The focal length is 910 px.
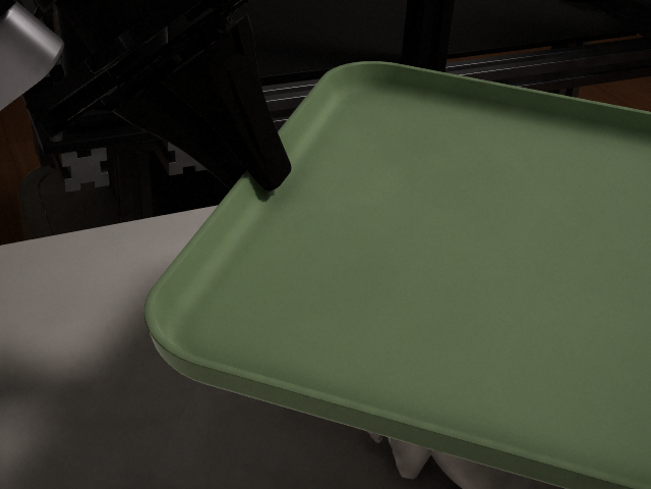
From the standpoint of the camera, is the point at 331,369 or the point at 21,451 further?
the point at 21,451

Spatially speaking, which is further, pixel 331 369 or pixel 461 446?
pixel 331 369

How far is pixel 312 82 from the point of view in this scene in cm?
79.3

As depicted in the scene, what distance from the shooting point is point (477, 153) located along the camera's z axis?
46.1 cm

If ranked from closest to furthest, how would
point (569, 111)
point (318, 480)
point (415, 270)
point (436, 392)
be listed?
point (436, 392), point (415, 270), point (318, 480), point (569, 111)

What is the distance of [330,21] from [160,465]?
574 millimetres

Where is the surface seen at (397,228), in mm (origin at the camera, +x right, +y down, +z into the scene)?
(32, -7, 403)

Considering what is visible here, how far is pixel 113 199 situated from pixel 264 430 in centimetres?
100.1

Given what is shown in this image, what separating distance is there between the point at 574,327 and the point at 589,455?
0.066m

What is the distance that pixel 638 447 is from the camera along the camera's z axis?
306 millimetres

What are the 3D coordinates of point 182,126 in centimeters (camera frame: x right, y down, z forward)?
(-6.2, -5.1, 39.6)

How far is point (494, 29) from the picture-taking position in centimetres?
91.0

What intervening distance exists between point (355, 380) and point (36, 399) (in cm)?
22.0

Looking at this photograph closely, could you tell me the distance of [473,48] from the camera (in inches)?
33.97

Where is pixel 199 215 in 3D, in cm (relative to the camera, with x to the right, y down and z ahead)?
(-8.7, -2.0, 62.8)

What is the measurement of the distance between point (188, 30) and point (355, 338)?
0.151 metres

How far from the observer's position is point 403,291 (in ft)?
1.204

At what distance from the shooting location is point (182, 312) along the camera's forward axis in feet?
1.141

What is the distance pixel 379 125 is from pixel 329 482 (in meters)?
0.184

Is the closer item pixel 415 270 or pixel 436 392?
pixel 436 392

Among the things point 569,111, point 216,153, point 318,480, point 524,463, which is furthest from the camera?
point 569,111

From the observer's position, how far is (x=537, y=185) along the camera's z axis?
1.439 feet

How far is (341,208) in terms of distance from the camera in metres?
0.414
